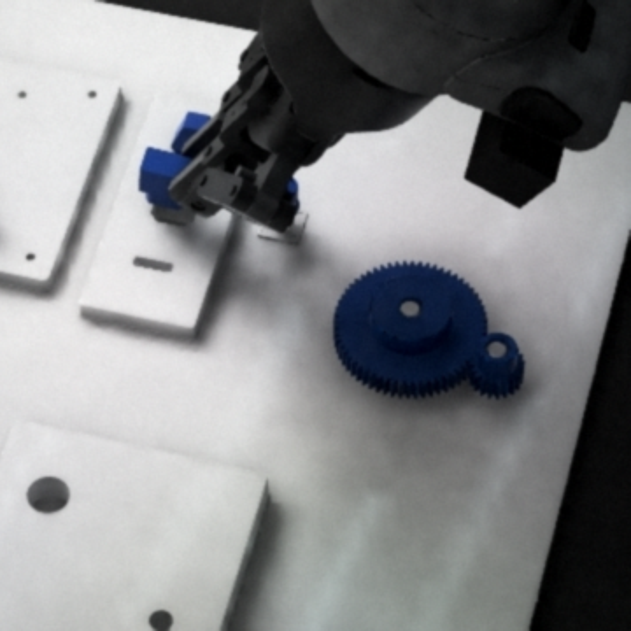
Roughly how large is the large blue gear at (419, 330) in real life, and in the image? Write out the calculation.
Actual span ≈ 6.2 cm
Opposite edges: (333, 330), (486, 330)
Apparent span = 486 - 333 = 153 px
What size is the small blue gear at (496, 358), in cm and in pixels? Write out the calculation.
Actual span ≈ 2.7 cm
Opposite edges: (496, 333), (496, 399)
Apparent span = 399 - 333 = 66 px
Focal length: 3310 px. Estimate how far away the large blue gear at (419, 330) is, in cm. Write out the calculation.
Distance = focal length * actual span / apparent span = 3310 * 6.2 / 153 = 134.1 cm
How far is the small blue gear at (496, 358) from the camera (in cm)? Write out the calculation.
Distance = focal length * actual span / apparent span = 3310 * 2.7 / 66 = 135.4 cm
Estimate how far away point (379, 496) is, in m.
1.309
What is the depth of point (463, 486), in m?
1.310
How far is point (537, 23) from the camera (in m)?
1.168
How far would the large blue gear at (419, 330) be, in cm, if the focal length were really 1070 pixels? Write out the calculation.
Distance = focal length * actual span / apparent span = 1070 * 6.2 / 153 = 43.4 cm
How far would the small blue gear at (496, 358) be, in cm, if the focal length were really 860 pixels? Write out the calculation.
Distance = focal length * actual span / apparent span = 860 * 2.7 / 66 = 35.2 cm
